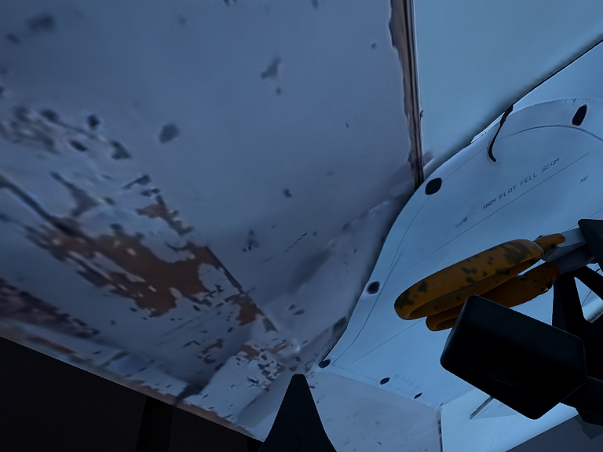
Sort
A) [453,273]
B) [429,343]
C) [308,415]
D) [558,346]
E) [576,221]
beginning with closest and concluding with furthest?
[308,415] → [558,346] → [453,273] → [576,221] → [429,343]

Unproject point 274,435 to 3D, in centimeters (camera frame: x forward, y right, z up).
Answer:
(6.5, -0.7, -5.6)

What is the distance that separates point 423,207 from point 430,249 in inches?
2.19

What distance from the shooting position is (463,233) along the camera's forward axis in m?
0.233

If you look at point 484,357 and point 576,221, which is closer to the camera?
point 484,357

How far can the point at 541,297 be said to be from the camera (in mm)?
374

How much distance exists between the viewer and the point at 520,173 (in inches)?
8.25

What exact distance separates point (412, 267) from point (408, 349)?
0.570 ft

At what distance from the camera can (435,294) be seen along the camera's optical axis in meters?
0.130

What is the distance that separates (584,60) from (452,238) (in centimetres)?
14.9

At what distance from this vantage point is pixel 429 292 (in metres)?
0.131

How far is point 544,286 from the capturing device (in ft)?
0.522

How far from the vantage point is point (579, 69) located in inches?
6.64

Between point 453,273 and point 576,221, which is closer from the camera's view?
point 453,273

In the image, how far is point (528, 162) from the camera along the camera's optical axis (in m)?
0.204

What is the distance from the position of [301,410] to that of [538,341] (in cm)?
10.1

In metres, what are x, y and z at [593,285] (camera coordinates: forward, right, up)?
(0.171, 0.204, -0.041)
